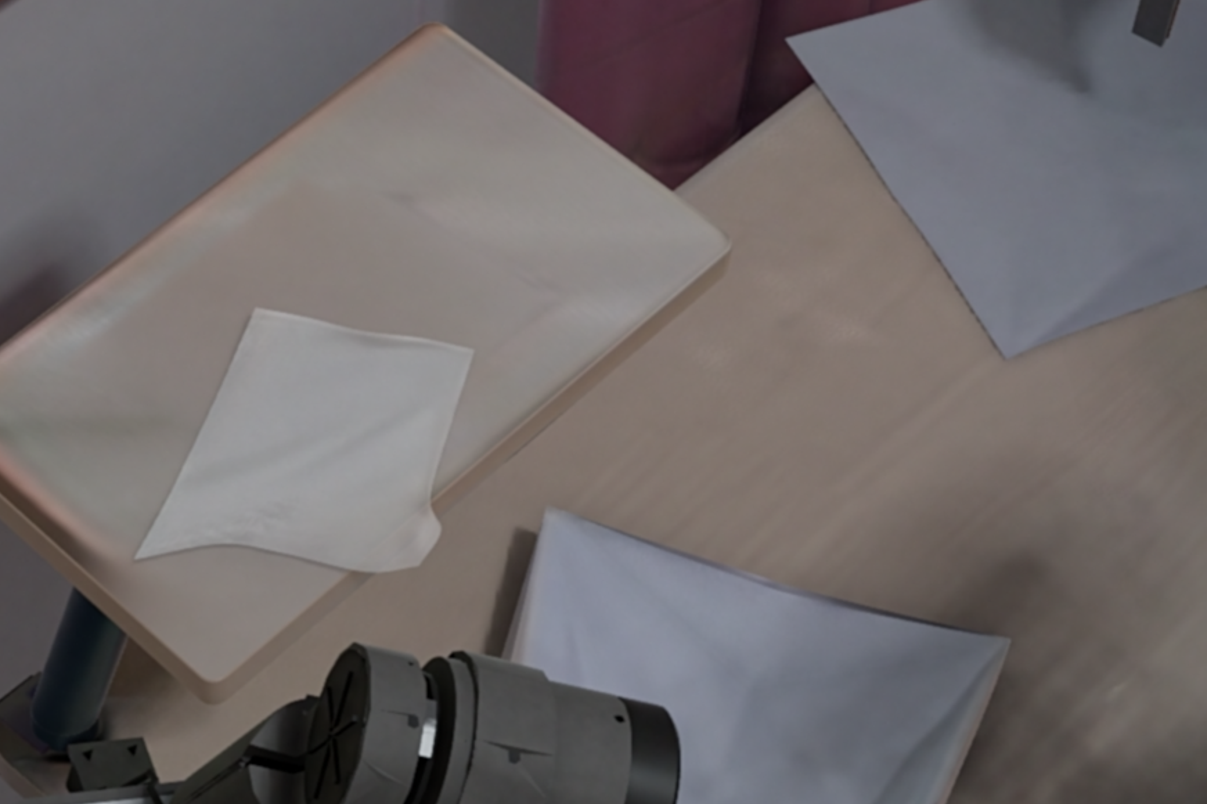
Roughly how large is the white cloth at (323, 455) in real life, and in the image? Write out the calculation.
Actual size ≈ 9.4 cm
Endpoints: (199, 433), (434, 476)
Size in pixels = √((434 − 199)² + (476 − 433)²) = 239 px
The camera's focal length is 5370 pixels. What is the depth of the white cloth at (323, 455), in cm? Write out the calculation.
Distance from the camera = focal length × actual size ÷ size in pixels = 5370 × 9.4 ÷ 239 = 211.2 cm
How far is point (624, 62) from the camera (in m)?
2.715
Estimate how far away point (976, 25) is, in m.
2.527
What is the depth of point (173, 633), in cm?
202.6
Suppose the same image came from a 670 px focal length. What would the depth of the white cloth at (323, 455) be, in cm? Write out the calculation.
Distance from the camera = focal length × actual size ÷ size in pixels = 670 × 9.4 ÷ 239 = 26.4 cm
